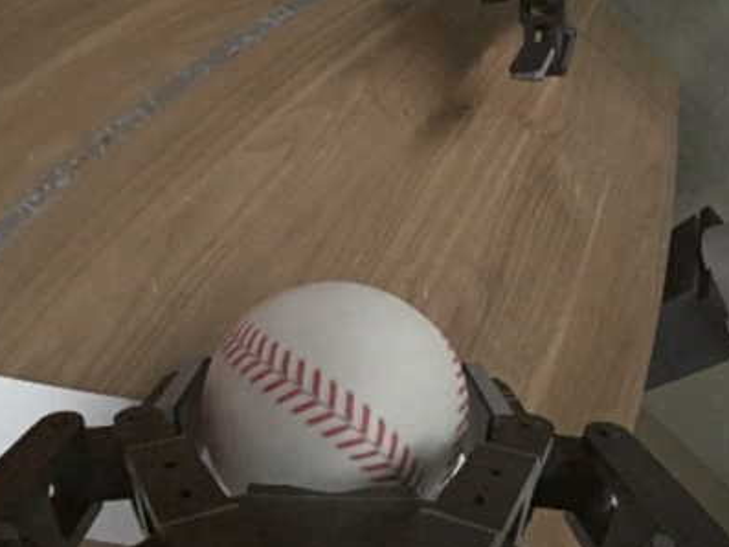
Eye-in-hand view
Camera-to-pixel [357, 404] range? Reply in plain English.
Depth: 10.2 cm.

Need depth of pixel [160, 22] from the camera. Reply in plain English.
That's 37.5 cm.

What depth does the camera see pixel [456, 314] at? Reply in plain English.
Close to 35.1 cm.

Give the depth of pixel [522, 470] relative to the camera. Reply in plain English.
Close to 8.0 cm.

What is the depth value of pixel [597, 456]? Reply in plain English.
9.4 cm from the camera.

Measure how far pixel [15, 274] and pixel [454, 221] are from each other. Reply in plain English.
It comes to 31.5 cm.

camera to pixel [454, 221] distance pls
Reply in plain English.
38.9 cm.

